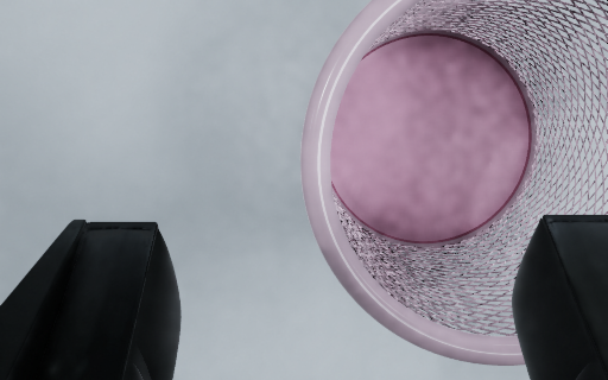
Operator: Could you estimate how far the pink pen holder located at (x=416, y=172) is from the camera?
Robot: ~8.7 inches
Operator: Checking alignment with the pink pen holder located at (x=416, y=172): does the arm go left or right?
Robot: right
Operator: The spot at (x=378, y=211) — how far ahead of the fingertips along the approach axis?
Robot: ~4.0 inches
Operator: How far does the hand need to go straight ahead to be even with the spot at (x=343, y=175)?
Robot: ~4.2 inches
